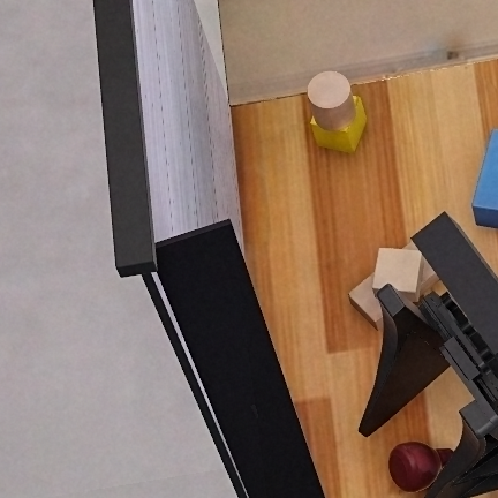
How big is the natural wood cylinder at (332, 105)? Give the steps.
Real size: about 4.0 cm
Endpoints: (324, 71), (339, 130)
Apparent size = sqrt((339 - 324)^2 + (130 - 71)^2) = 61 px
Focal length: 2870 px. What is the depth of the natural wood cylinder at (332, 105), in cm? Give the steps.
Distance = focal length * real size / apparent size = 2870 * 4.0 / 61 = 188.2 cm
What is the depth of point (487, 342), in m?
1.596
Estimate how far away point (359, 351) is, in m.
1.828
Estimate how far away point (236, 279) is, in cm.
147.4
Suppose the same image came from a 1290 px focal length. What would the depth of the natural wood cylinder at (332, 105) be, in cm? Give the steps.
Distance = focal length * real size / apparent size = 1290 * 4.0 / 61 = 84.6 cm
